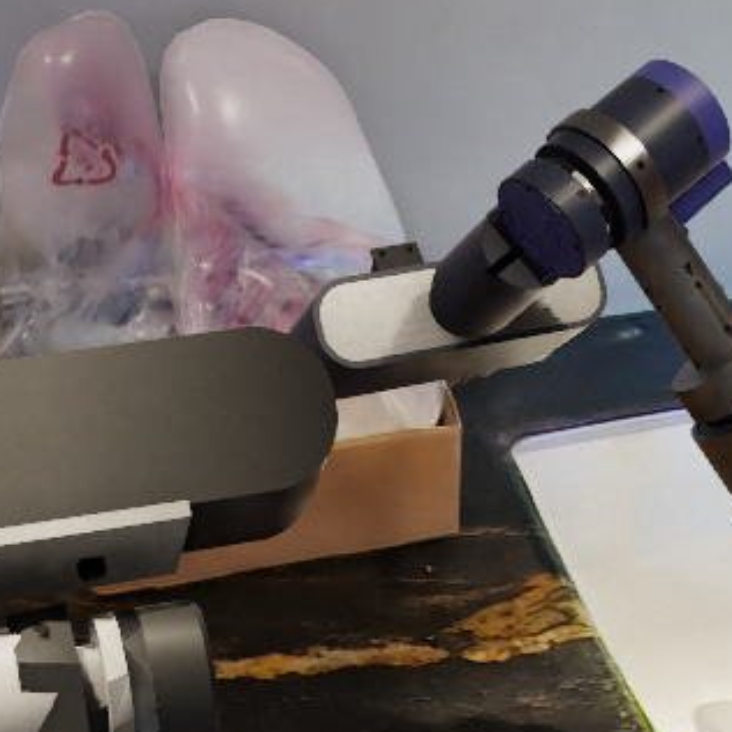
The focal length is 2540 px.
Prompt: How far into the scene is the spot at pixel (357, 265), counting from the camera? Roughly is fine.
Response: Roughly 1.6m from the viewpoint.

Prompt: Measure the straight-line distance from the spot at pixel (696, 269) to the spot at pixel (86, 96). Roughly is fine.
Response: I get 0.5m.

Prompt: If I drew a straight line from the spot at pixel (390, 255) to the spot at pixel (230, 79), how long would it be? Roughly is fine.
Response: My estimate is 0.2m.

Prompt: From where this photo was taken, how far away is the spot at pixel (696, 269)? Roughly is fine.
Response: 1.2m or so.

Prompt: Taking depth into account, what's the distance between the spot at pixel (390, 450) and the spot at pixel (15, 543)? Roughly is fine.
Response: About 0.9m.

